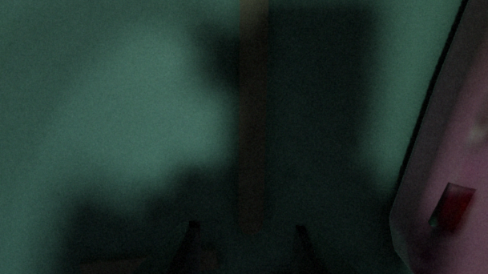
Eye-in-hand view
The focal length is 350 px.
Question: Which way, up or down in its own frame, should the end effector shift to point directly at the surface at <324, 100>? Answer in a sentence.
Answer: In the end effector's frame, pointing straight at the surface at <324, 100> requires the gripper to move up.

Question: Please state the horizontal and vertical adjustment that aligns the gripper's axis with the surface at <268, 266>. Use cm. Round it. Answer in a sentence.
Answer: The alignment correction needed for the surface at <268, 266> in the end effector's frame is 1 cm right and 4 cm down.

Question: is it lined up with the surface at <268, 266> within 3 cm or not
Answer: No.

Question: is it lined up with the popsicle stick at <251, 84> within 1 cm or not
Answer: No.

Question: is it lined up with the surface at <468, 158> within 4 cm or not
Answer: No.

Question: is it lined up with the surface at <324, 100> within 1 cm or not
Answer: No.

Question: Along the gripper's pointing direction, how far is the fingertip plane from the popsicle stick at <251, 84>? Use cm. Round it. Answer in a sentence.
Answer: To be level with the popsicle stick at <251, 84>, the gripper must still advance 5 cm.

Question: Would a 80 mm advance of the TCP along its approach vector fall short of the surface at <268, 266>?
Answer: No.

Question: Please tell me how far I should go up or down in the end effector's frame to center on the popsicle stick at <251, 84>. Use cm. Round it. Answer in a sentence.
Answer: The TCP, moving up or down in gripper coordinates to center on the popsicle stick at <251, 84>, needs to go 3 cm up.

